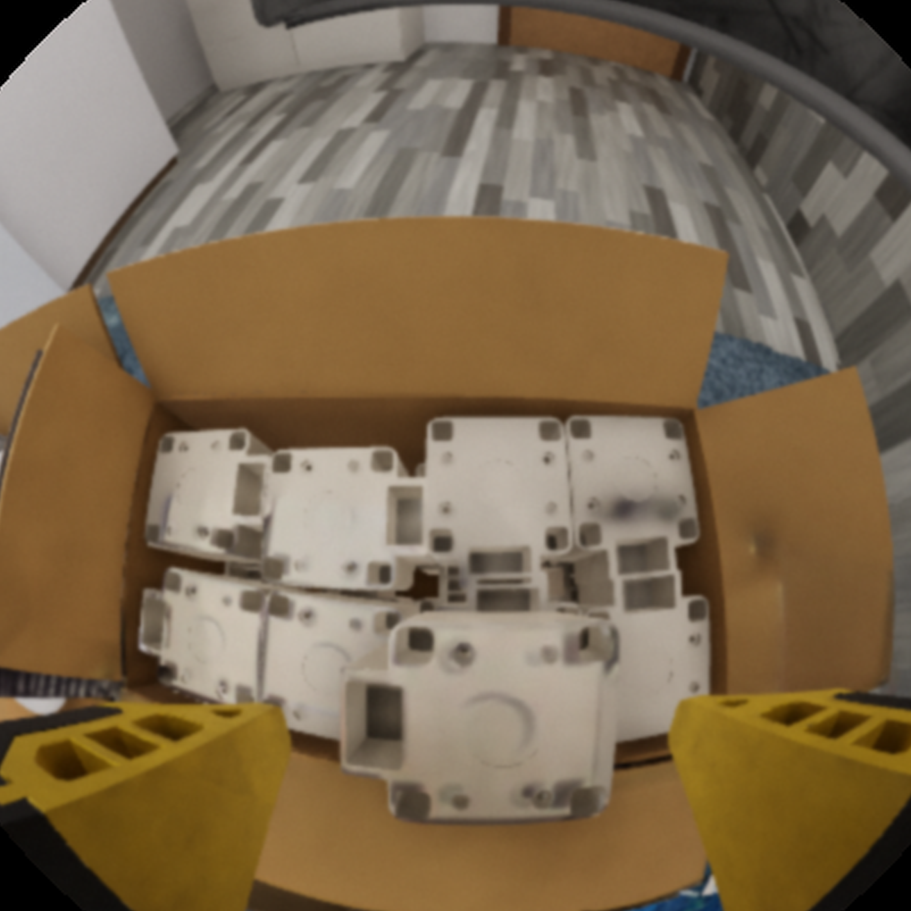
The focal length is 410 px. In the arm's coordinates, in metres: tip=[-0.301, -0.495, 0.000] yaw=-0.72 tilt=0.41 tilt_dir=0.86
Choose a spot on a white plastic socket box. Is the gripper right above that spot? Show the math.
White plastic socket box: pixel (432, 728)
Where the gripper would land: (480, 716)
Gap right in the image ≈ -0.012 m
Gap up in the image ≈ -0.003 m
Image right, in the arm's axes = (cos(yaw), sin(yaw)) = (cos(-0.72), sin(-0.72)) = (0.752, -0.659)
Image up, in the arm's axes = (-sin(yaw), cos(yaw)) = (0.659, 0.752)
Move = gap right * image right + gap up * image up = -0.012 * (0.752, -0.659) + (-0.003) * (0.659, 0.752) = (-0.011, 0.006) m
Target = tip + move = (-0.301, -0.495) + (-0.011, 0.006) = (-0.312, -0.489) m
Length of the move = sqrt((-0.011)^2 + 0.006^2) = 0.013 m
Lined up (within 0.02 m)? 0.013 < 0.02, so yes
